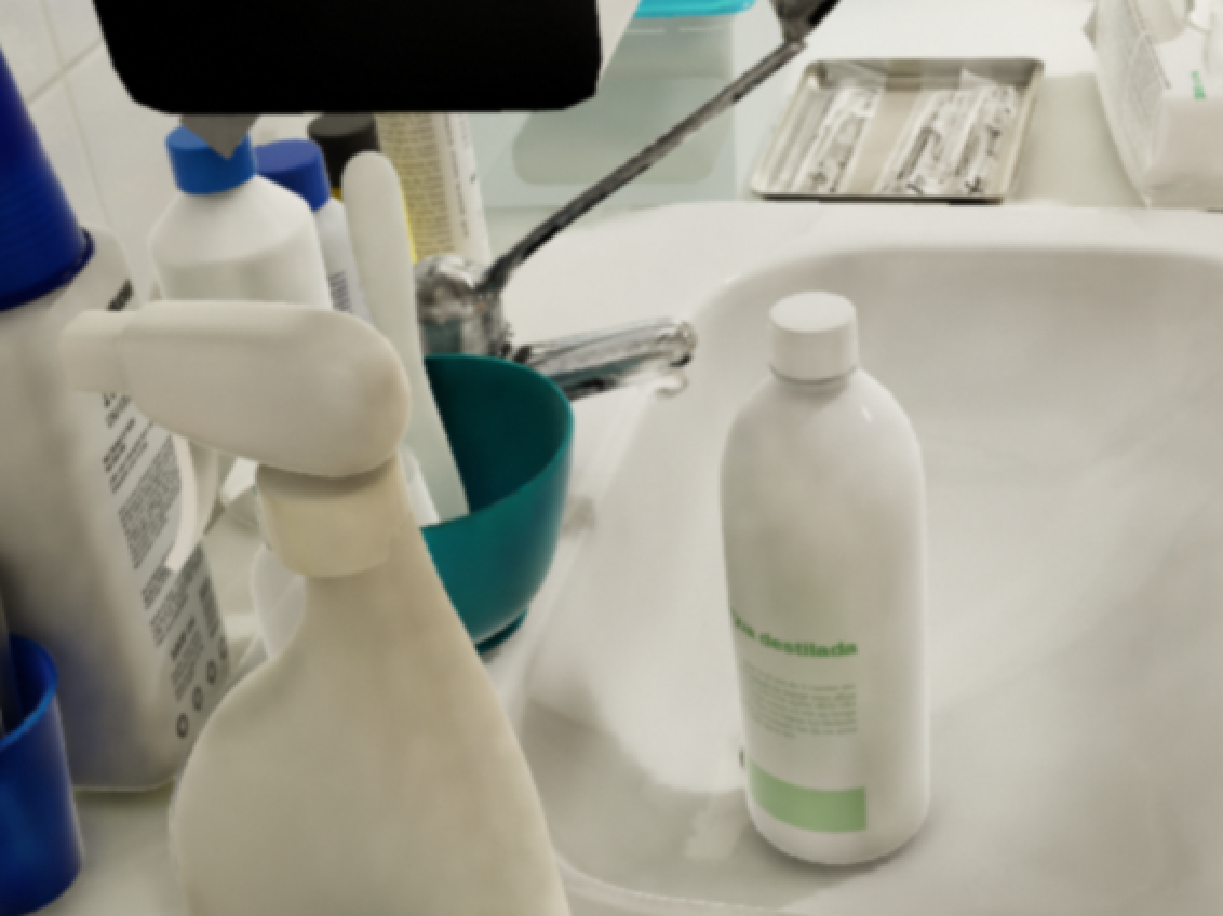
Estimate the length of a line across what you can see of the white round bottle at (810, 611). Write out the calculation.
Real span ≈ 7.8 cm
Edge pixels: (730, 614), (926, 607)
Span in the image = √((926 − 730)² + (614 − 607)²) = 196 px
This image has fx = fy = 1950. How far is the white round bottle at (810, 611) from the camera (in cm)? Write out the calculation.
Distance = focal length × real span / span in the image = 1950 × 7.8 / 196 = 77.6 cm
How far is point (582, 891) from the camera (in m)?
0.648
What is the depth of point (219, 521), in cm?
89.2
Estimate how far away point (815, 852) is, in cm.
83.0
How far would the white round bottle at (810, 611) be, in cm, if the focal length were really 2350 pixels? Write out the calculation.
Distance = focal length × real span / span in the image = 2350 × 7.8 / 196 = 93.5 cm
